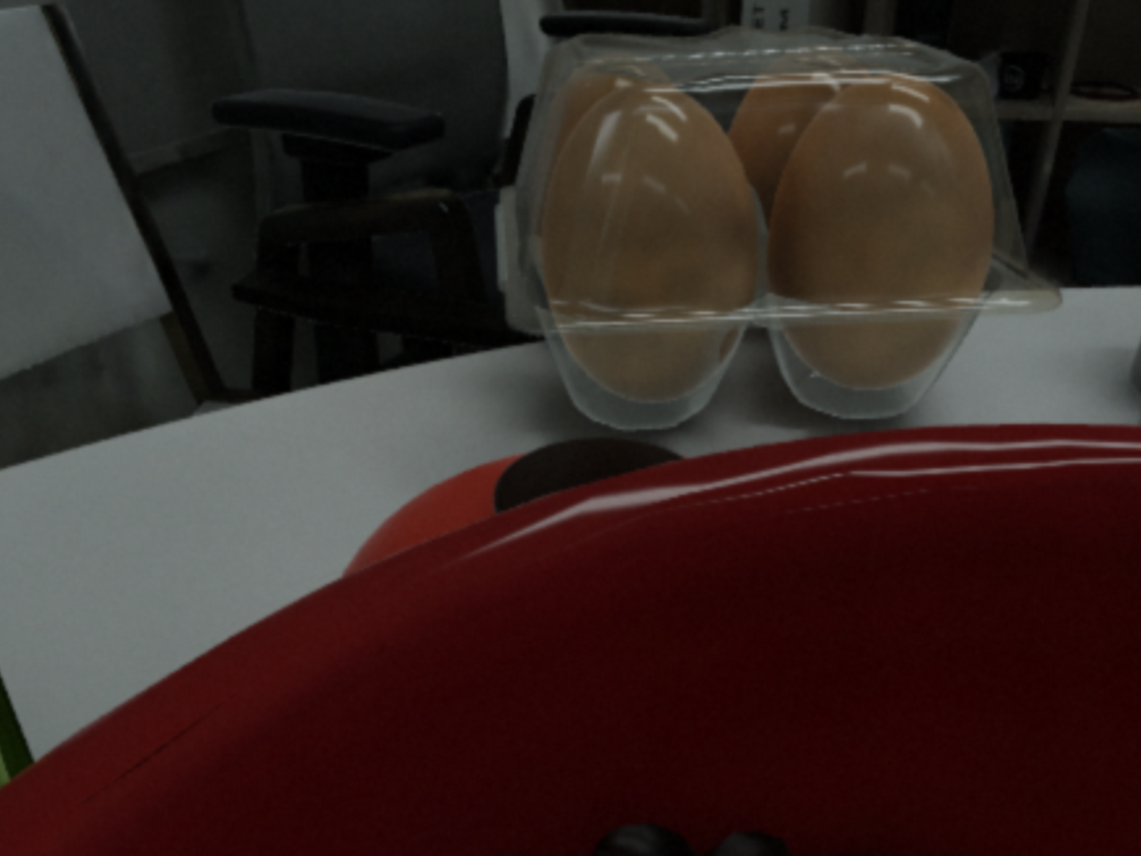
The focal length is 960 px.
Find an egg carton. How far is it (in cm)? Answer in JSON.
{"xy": [872, 239], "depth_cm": 17.4}
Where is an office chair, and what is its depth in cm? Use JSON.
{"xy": [399, 37], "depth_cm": 119.5}
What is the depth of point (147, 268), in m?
0.971
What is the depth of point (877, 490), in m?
0.080
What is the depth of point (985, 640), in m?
0.082
